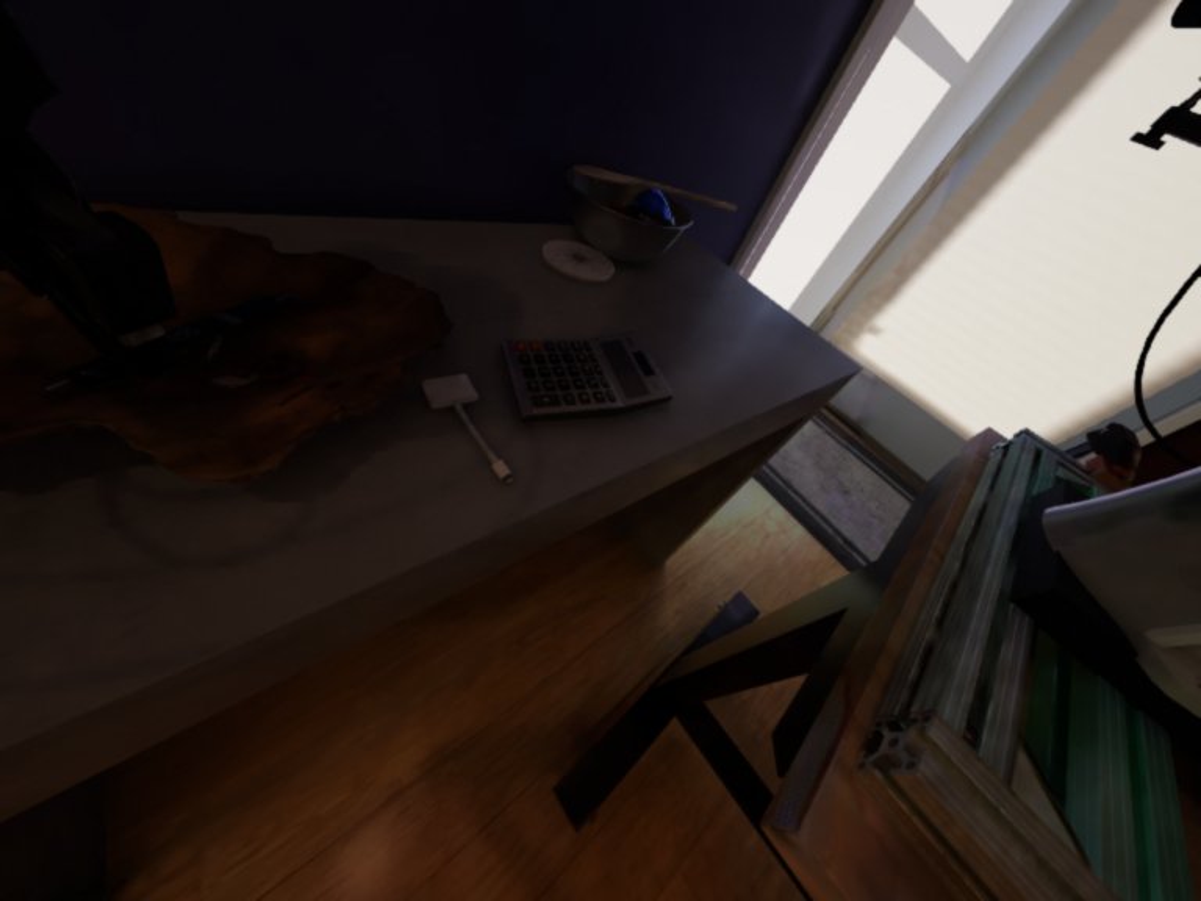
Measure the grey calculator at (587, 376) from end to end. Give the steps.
Physical size ≈ 14.4 cm
Edge pixels: (509, 381), (659, 372)
Apparent size = √((659 - 509)² + (381 - 372)²) = 150 px
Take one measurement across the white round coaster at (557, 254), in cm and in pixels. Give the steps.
Physical size ≈ 10.3 cm
Edge pixels: (541, 249), (612, 272)
Apparent size = √((612 - 541)² + (272 - 249)²) = 75 px
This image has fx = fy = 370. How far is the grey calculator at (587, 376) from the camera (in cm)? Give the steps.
Distance = focal length · physical size / apparent size = 370 · 14.4 / 150 = 35.5 cm
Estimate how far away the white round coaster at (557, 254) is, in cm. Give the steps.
Distance = focal length · physical size / apparent size = 370 · 10.3 / 75 = 50.8 cm
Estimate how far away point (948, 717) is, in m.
0.186
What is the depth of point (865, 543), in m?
1.405
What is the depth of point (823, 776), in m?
0.189
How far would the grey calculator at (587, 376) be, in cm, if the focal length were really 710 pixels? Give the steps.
Distance = focal length · physical size / apparent size = 710 · 14.4 / 150 = 68.2 cm
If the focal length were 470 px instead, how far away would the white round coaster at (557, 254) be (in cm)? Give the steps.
Distance = focal length · physical size / apparent size = 470 · 10.3 / 75 = 64.5 cm
